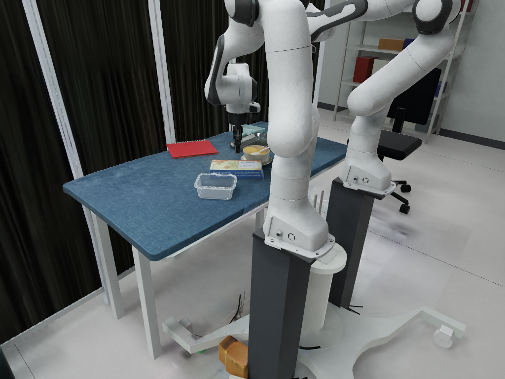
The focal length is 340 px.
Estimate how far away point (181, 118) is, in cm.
178.2
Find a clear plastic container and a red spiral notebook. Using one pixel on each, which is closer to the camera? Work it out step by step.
Clear plastic container: pixel (203, 183), depth: about 130.6 cm
Red spiral notebook: pixel (204, 145), depth: about 166.9 cm
Depths: 130.6 < 166.9
Answer: clear plastic container
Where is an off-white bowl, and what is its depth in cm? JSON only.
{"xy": [253, 157], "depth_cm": 147.0}
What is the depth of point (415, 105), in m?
2.633
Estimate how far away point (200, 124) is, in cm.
191.4
